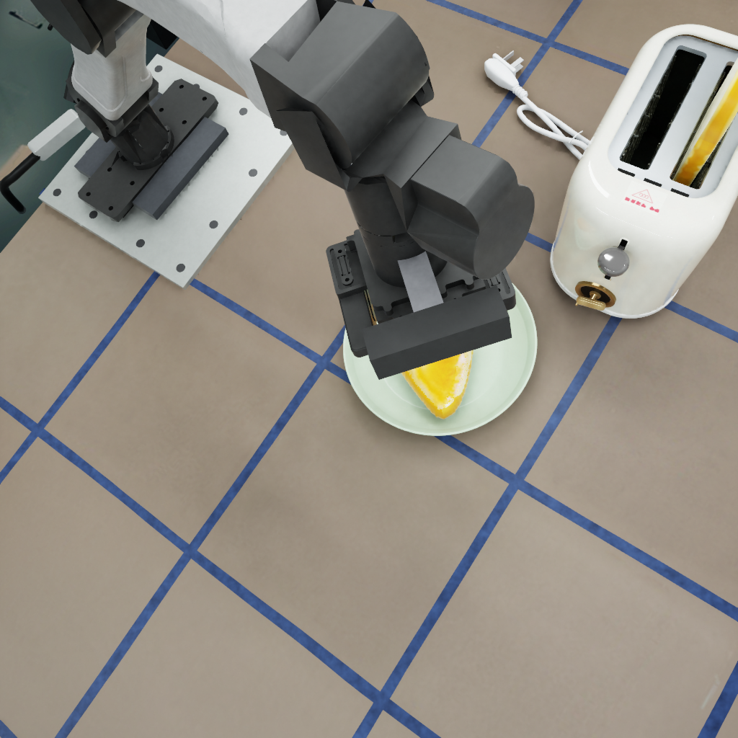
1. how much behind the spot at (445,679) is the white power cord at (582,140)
The camera's distance to the white power cord at (582,140) is greater than its distance to the spot at (445,679) by 156 mm.
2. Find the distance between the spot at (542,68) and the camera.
The depth of the spot at (542,68) is 830 mm.
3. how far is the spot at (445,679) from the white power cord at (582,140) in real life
In the real scene, the white power cord at (582,140) and the spot at (445,679) are separated by 583 mm, point to point.
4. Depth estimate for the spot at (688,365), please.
The camera sees the spot at (688,365) at a depth of 682 mm.
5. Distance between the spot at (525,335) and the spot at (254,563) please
Taking depth into account, the spot at (525,335) and the spot at (254,563) are 353 mm apart.
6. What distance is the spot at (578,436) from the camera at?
From the look of it, the spot at (578,436) is 677 mm from the camera.
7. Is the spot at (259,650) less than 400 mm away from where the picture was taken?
no
